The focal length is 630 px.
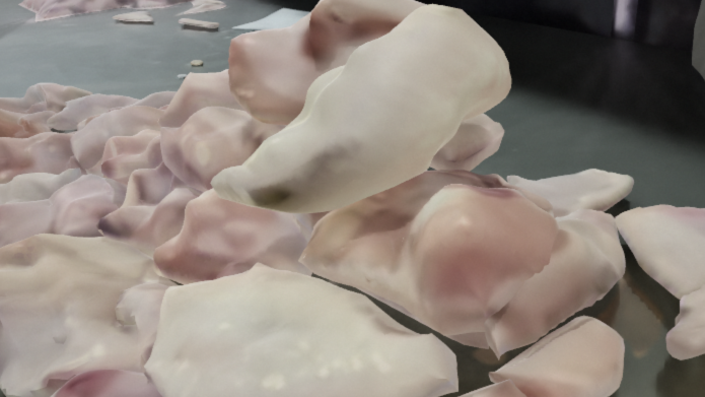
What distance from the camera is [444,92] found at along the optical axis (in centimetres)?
16.2

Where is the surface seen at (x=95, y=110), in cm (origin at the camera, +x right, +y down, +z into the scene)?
(-16.0, -5.5, 40.4)

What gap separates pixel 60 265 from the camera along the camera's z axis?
0.652 feet

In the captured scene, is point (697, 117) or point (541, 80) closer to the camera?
point (697, 117)

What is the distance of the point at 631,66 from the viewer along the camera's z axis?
51.0 centimetres

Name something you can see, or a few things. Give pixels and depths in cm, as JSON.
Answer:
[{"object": "raw chicken", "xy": [549, 293], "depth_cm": 15.1}, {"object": "white chicken wing", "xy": [213, 348], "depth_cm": 14.9}]

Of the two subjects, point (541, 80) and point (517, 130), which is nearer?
point (517, 130)

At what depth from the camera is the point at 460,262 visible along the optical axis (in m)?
0.14

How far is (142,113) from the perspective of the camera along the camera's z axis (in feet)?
1.06

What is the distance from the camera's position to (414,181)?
19.5cm

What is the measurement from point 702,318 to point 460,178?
8.1 centimetres

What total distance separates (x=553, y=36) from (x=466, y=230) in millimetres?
577

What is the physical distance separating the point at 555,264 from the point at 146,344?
11.0cm

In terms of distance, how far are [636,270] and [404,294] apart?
110mm

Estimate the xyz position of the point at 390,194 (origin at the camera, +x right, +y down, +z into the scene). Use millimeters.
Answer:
(12, -1, 187)

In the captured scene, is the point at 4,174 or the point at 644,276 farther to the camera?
the point at 4,174

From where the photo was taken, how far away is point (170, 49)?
27.12 inches

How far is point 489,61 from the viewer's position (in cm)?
16.8
